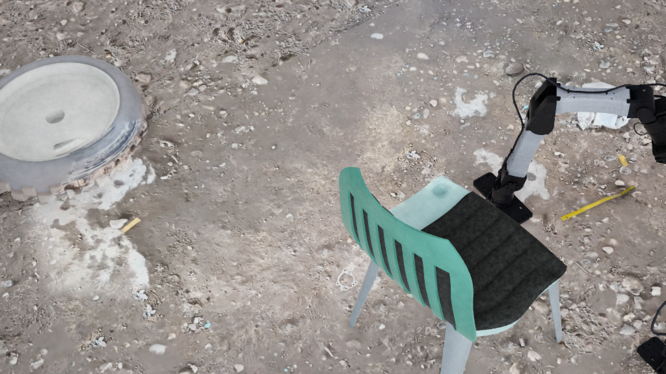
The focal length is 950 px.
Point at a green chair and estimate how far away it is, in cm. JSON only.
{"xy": [466, 236], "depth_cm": 236.3}
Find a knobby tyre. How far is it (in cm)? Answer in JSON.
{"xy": [69, 124], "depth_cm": 296.2}
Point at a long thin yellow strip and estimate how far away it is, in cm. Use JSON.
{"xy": [566, 217], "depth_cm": 272.7}
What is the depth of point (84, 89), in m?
3.065
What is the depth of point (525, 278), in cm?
226.4
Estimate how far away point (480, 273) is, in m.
2.288
